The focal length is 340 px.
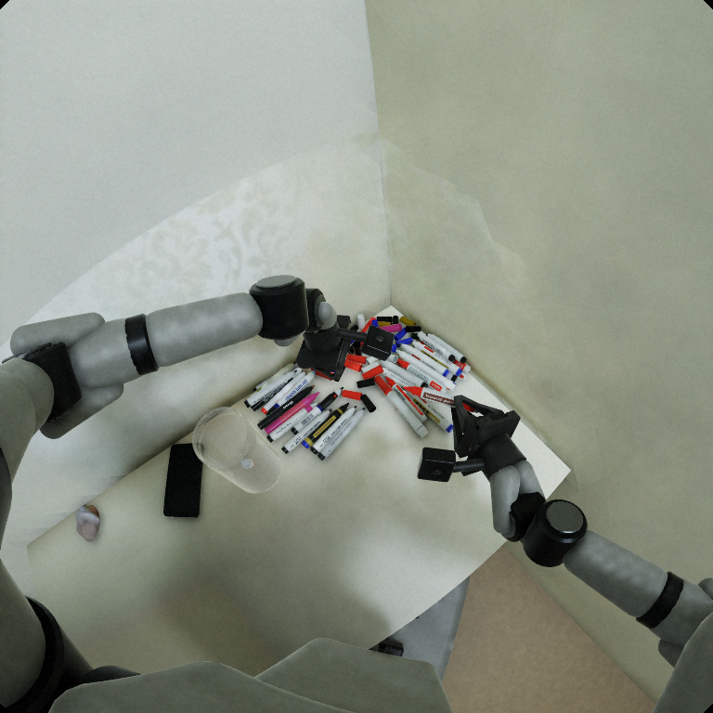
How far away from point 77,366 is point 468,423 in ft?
1.490

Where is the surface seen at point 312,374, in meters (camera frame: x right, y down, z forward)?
(-0.093, 0.038, 0.720)

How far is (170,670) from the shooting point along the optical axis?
9.4cm

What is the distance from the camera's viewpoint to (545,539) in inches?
11.30

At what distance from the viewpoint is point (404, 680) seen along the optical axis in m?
0.224

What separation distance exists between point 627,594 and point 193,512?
2.268 ft

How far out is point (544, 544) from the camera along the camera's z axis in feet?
0.947

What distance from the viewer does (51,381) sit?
0.222 meters

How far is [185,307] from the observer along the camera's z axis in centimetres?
32.1

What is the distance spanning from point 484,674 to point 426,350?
3.888ft

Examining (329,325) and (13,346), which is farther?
(329,325)

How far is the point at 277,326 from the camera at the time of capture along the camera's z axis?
0.362 meters

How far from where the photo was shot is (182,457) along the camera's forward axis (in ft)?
2.097

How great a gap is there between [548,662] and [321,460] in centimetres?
121.2

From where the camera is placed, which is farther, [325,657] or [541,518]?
[541,518]

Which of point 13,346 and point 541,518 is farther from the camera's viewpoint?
point 541,518

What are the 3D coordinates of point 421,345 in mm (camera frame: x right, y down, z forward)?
(137, -22, 709)
